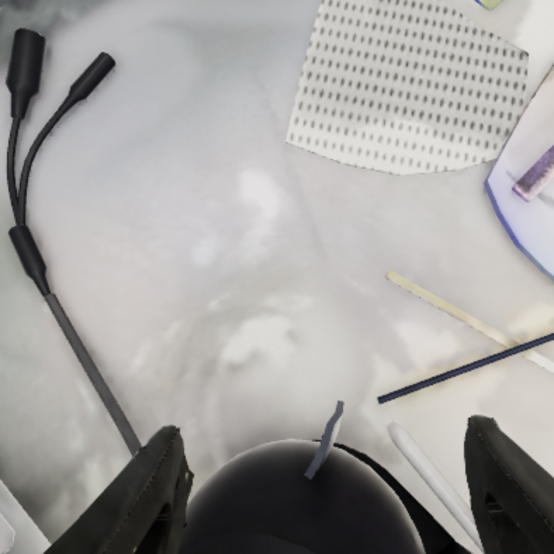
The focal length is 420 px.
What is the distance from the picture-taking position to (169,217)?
0.25 m

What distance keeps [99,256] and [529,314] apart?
246 mm

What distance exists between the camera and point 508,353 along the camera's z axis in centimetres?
22.0

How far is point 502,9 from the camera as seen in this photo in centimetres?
24.6

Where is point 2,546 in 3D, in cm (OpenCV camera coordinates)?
(-10.1, 9.9, 17.4)

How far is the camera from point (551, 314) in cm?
22.5

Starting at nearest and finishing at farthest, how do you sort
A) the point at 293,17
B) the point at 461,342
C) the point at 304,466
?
the point at 304,466 < the point at 461,342 < the point at 293,17

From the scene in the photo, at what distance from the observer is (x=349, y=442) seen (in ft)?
0.75

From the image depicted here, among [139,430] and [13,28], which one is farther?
[13,28]

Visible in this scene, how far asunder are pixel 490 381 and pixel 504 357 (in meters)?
0.01

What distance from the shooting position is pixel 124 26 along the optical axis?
26.7 cm

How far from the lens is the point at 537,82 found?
239 millimetres

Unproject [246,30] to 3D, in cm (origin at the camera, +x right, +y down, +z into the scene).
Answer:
(-1.8, -16.0, 26.0)

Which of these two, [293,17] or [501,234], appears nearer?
[501,234]

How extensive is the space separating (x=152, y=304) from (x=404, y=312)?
0.14 metres

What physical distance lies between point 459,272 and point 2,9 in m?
0.34

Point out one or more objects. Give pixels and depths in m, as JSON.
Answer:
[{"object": "dotted sheet", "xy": [369, 41], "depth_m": 0.249}, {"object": "thin dark stick", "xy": [504, 356], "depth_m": 0.220}, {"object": "small purple block", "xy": [527, 186], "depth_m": 0.222}]

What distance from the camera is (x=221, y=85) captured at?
0.843 feet
